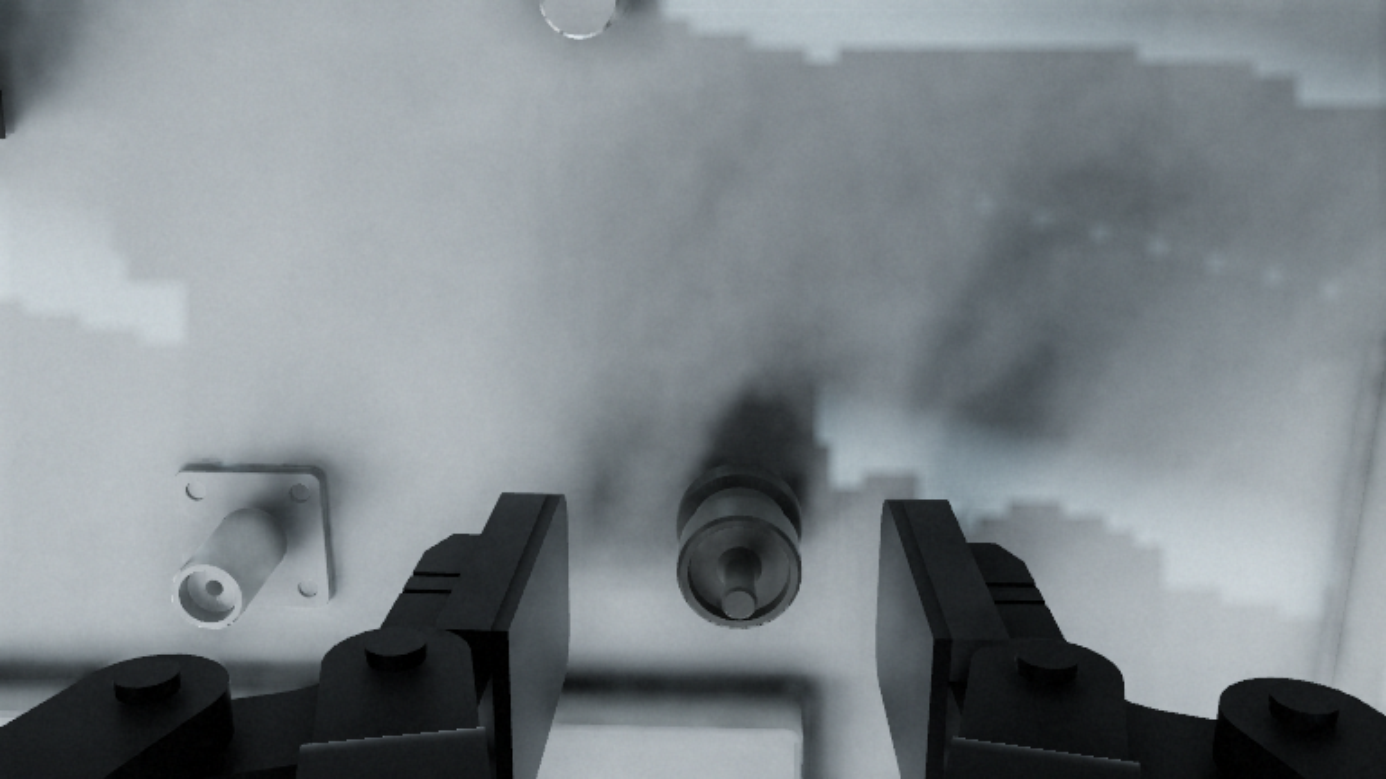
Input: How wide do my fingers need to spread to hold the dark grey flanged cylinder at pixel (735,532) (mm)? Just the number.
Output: 13
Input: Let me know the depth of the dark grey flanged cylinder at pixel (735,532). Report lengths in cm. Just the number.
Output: 15.3
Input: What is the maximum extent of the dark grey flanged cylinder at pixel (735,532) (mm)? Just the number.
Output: 19
